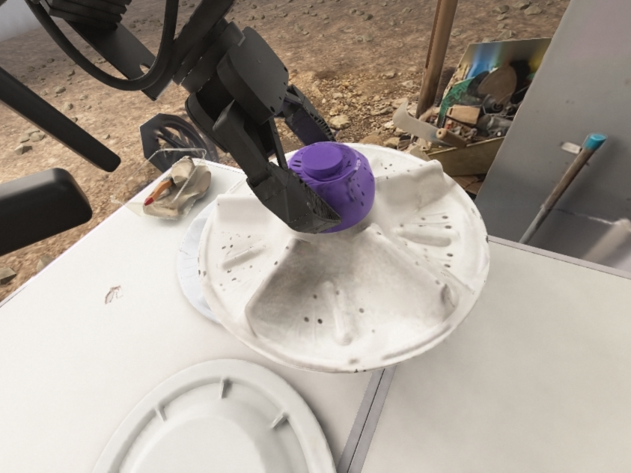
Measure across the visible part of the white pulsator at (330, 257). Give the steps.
Actual size ~ 30.1 cm
Opposite edges: (198, 250), (488, 266)
Size in pixels = sqrt((488 - 198)**2 + (266 - 250)**2) = 290 px
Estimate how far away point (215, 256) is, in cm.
32.0
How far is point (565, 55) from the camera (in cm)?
62.4
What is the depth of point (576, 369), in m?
0.287
